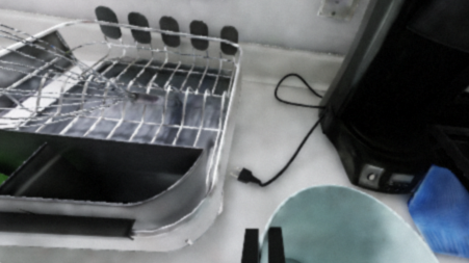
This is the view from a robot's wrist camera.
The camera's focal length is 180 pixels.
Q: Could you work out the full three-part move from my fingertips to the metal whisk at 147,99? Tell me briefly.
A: Shift 16.5 cm left, 8.3 cm up and 18.2 cm forward.
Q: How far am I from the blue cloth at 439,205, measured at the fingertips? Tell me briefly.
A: 36.7 cm in a straight line.
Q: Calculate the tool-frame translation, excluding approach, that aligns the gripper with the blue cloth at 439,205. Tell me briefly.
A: Shift 29.2 cm right and 8.9 cm down.
